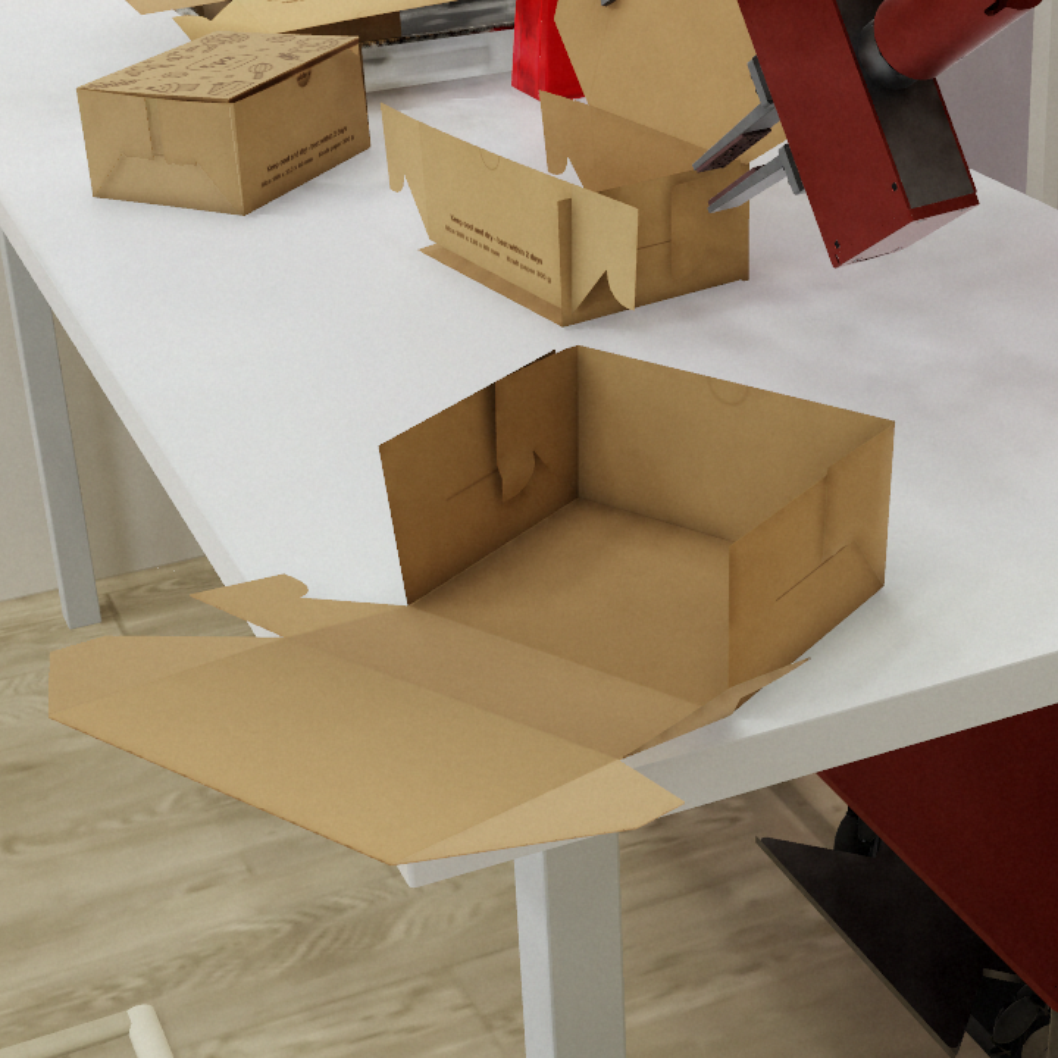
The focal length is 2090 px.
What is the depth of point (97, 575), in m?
2.632
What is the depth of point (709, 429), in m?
0.925
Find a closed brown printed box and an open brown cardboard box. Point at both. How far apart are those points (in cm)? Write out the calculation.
Closed brown printed box: pixel (210, 88), depth ≈ 137.1 cm
Open brown cardboard box: pixel (622, 528), depth ≈ 95.4 cm
Gap across the image ≈ 38.8 cm
Depth gap = 137.1 − 95.4 = 41.7 cm
Straight-line distance = √(gap across the image² + depth gap²) = √(38.8² + 41.7²) = 57.0 cm
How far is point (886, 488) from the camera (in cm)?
87.3
